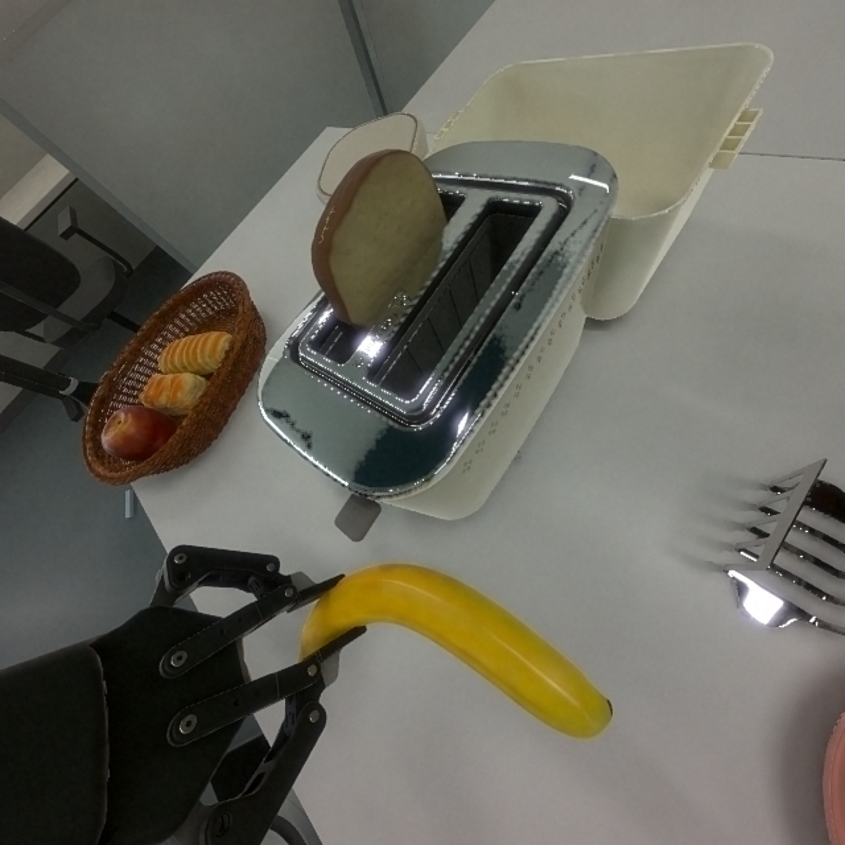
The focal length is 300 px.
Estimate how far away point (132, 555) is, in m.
1.454
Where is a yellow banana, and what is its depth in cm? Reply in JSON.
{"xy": [568, 701], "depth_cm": 14.3}
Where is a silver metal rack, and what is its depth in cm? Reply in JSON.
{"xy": [763, 609], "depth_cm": 21.4}
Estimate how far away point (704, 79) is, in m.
0.259
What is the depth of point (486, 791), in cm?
22.8
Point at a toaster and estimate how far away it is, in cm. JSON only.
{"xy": [412, 435], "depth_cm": 14.9}
